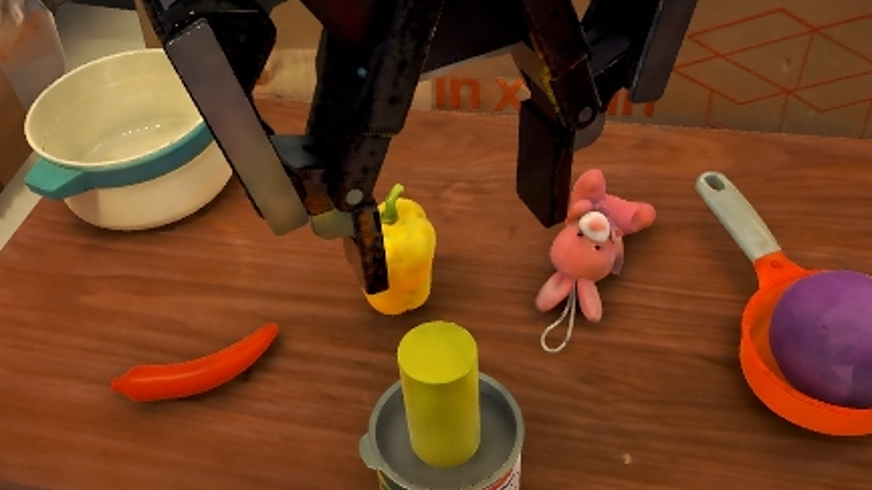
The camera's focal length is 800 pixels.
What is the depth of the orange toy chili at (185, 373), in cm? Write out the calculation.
Real size ≈ 7.7 cm
Edges: (124, 393), (266, 348)
Apparent size = √((266 − 124)² + (393 − 348)²) = 149 px
Depth = focal length × real size / apparent size = 800 × 7.7 / 149 = 41.3 cm
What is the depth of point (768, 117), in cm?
54.7
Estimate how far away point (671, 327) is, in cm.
42.9
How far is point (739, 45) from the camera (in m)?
0.520
